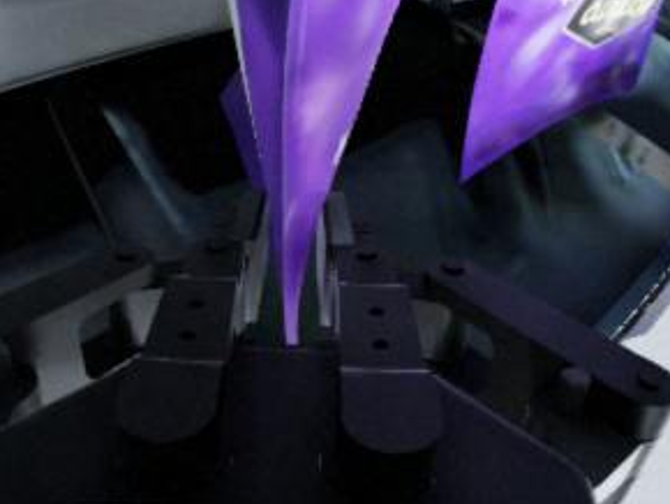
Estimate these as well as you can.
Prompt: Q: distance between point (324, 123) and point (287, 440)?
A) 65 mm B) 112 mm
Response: A

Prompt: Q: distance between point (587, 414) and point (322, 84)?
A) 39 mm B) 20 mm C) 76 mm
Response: C

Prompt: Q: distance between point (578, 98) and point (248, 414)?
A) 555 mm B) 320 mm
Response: B

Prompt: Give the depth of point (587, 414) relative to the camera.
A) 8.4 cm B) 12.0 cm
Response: A

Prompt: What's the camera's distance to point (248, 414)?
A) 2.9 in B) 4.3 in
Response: A

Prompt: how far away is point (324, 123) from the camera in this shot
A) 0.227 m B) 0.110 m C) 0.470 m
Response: B

